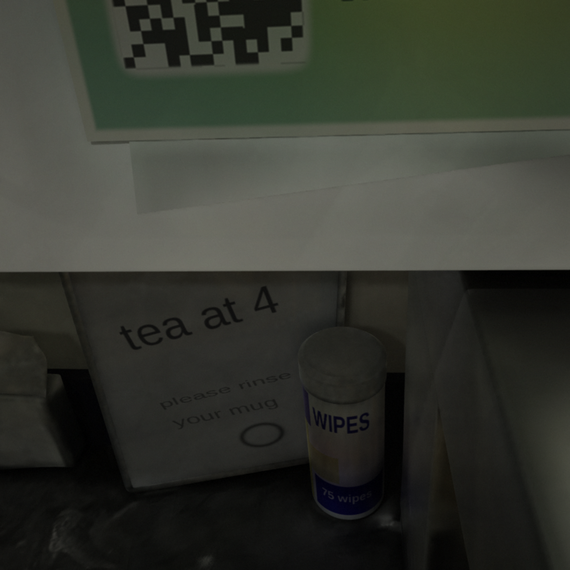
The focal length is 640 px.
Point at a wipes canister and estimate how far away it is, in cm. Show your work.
Position in the image: (335, 445)
Edges: (308, 452), (384, 451)
Size in the image = √((384 - 308)² + (452 - 451)²) = 76 px
True size ≈ 7.6 cm
Depth = focal length · true size / size in the image = 640 · 7.6 / 76 = 64.0 cm
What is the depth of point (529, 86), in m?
0.20
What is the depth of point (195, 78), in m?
0.21
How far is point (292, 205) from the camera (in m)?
0.24
